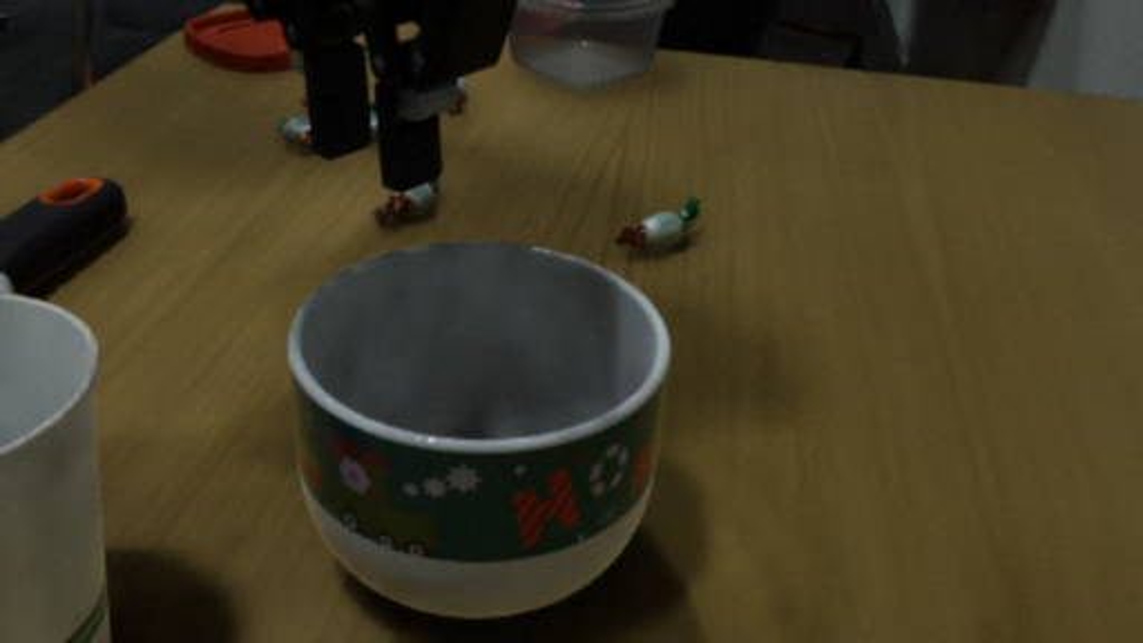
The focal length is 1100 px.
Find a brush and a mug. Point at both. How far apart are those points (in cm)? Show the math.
Brush: pixel (34, 246), depth ≈ 50.4 cm
Mug: pixel (474, 416), depth ≈ 42.3 cm
Gap in the image plane ≈ 22.1 cm
Depth gap = 50.4 - 42.3 = 8.1 cm
Distance = √(gap in the image plane² + depth gap²) = √(22.1² + 8.1²) = 23.5 cm
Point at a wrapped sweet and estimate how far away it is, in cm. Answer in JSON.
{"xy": [661, 224], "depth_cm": 57.6}
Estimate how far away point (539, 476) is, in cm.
30.5
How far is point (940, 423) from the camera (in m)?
0.468
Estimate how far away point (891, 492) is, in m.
0.427
